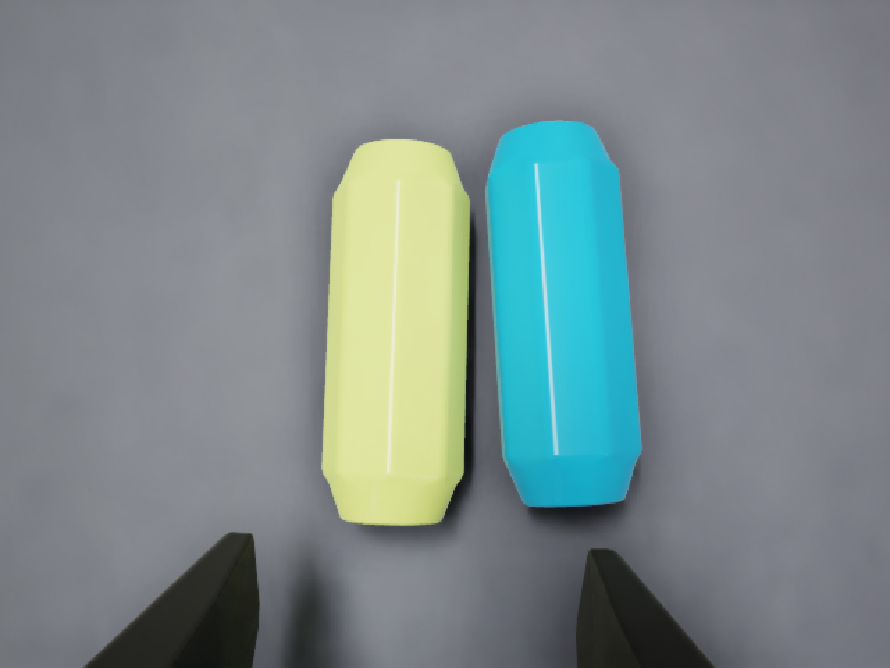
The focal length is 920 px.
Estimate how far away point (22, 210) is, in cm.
13.9
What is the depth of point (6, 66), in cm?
14.2
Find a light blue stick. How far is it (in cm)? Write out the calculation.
Pixel: (538, 194)
Edge pixels: (545, 121), (576, 506)
Apparent size = √((576 - 545)² + (506 - 121)²) = 386 px
Actual size ≈ 5.1 cm
Depth = focal length × actual size / apparent size = 920 × 5.1 / 386 = 12.2 cm
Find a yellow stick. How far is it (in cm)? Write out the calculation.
Pixel: (376, 238)
Edge pixels: (391, 525), (400, 139)
Apparent size = √((400 - 391)² + (525 - 139)²) = 386 px
Actual size ≈ 5.1 cm
Depth = focal length × actual size / apparent size = 920 × 5.1 / 386 = 12.2 cm
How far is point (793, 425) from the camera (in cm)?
13.7
